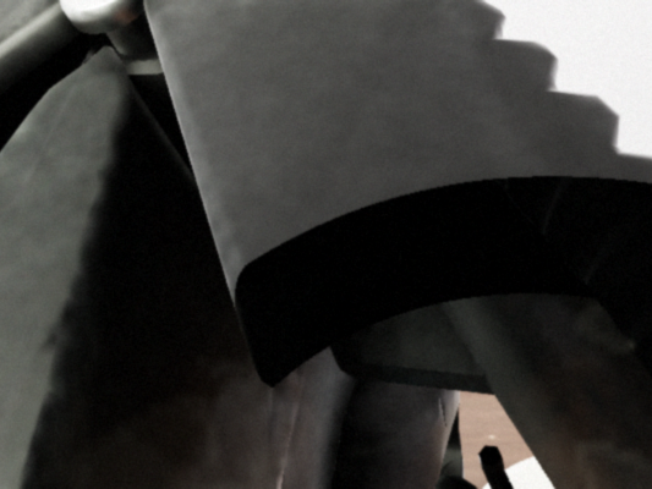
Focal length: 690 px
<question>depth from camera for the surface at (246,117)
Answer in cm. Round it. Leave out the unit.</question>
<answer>2</answer>
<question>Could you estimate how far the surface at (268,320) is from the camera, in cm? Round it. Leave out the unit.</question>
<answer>2</answer>
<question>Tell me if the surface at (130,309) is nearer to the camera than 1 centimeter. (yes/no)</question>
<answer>No.</answer>
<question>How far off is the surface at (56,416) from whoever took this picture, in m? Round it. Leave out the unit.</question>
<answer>0.02</answer>
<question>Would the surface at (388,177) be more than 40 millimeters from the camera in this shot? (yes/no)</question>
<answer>No.</answer>
